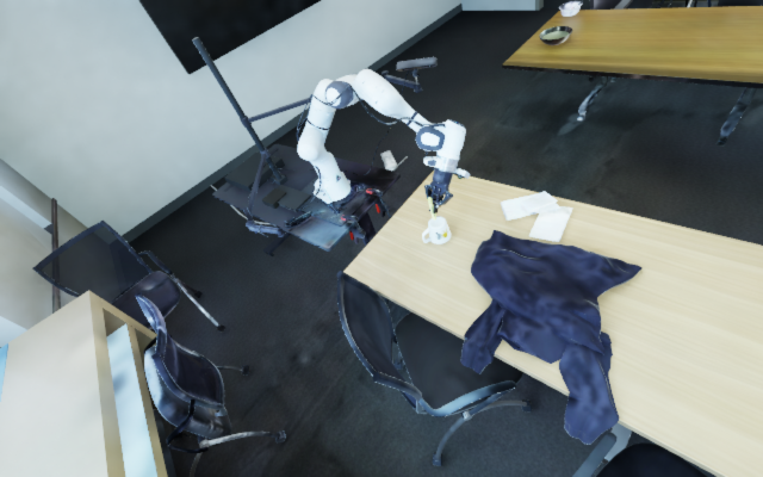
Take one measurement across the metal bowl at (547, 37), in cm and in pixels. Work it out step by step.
Physical size ≈ 20.4 cm
Opposite edges: (538, 35), (569, 35)
Size in the image = 569 − 538 = 31 px
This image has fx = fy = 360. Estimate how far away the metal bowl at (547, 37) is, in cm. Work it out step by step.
Distance = focal length × physical size ÷ size in the image = 360 × 20.4 ÷ 31 = 236.9 cm
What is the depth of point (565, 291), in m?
1.193
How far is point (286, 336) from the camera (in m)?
2.347
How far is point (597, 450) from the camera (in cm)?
104.2
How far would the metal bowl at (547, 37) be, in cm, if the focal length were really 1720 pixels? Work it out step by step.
Distance = focal length × physical size ÷ size in the image = 1720 × 20.4 ÷ 31 = 1131.9 cm
